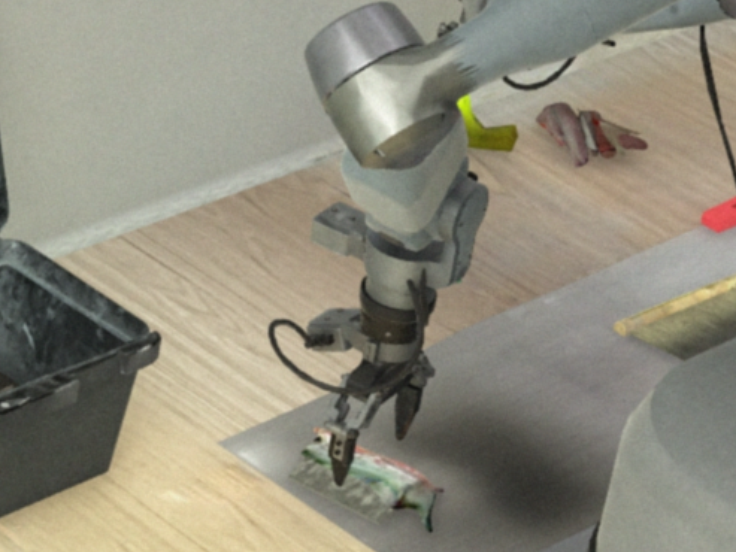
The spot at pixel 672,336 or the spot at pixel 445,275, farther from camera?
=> the spot at pixel 672,336
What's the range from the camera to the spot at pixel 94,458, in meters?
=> 2.96 meters
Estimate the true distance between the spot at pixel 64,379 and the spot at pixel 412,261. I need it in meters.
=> 0.32 meters
